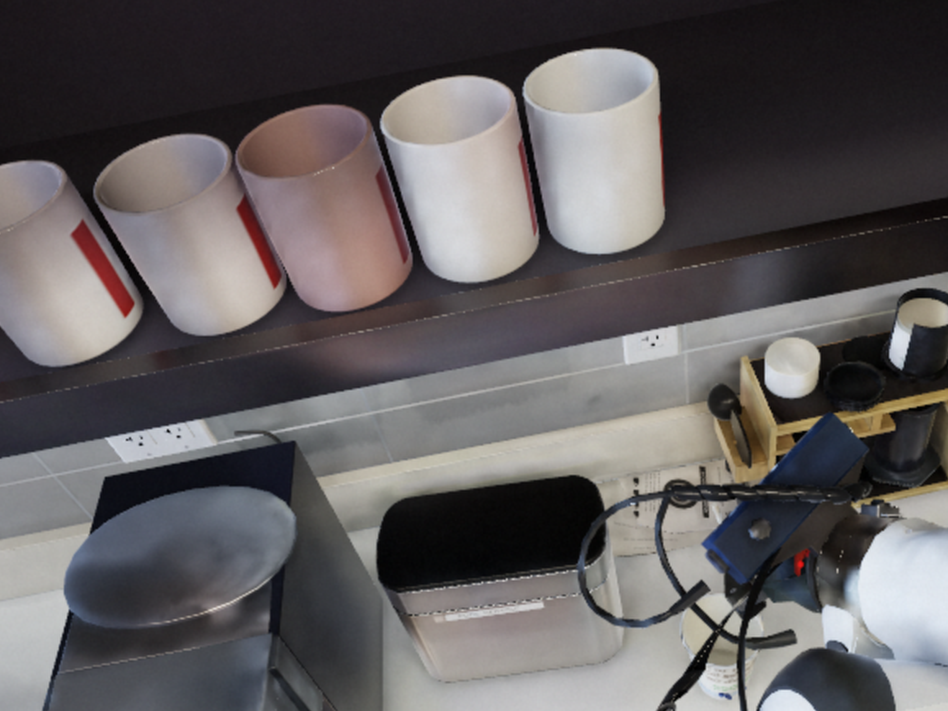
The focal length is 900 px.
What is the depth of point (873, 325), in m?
1.130
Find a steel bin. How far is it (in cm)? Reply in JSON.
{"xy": [513, 549], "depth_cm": 92.9}
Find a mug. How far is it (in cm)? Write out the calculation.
Location: (205, 200)
Edge pixels: (146, 142), (239, 329)
Size in the image = √((239 - 146)² + (329 - 142)²) = 209 px
Physical size ≈ 12.3 cm
Distance = focal length × physical size / size in the image = 900 × 12.3 / 209 = 53.0 cm
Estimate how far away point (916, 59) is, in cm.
68.9
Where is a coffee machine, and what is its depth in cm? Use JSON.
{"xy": [203, 690], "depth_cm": 74.5}
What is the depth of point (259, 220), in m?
0.554
